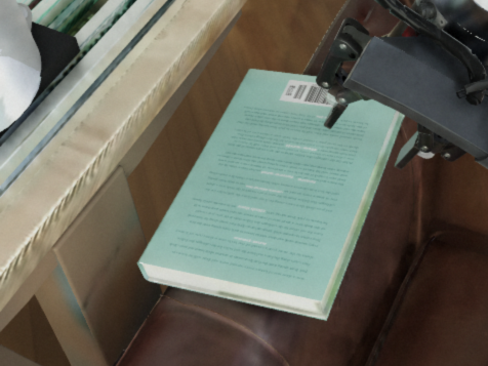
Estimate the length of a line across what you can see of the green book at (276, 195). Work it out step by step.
Physical span ≈ 15.9 cm
Opposite edges: (195, 164), (361, 228)
Span in pixels = √((361 − 195)² + (228 − 164)²) = 178 px
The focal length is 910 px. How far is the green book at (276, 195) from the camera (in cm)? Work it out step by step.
Depth = focal length × physical span ÷ span in pixels = 910 × 15.9 ÷ 178 = 81.3 cm
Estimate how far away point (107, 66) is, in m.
0.765
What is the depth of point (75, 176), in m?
0.719
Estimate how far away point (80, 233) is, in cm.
77.5
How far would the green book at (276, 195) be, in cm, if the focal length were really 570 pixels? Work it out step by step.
Depth = focal length × physical span ÷ span in pixels = 570 × 15.9 ÷ 178 = 50.9 cm
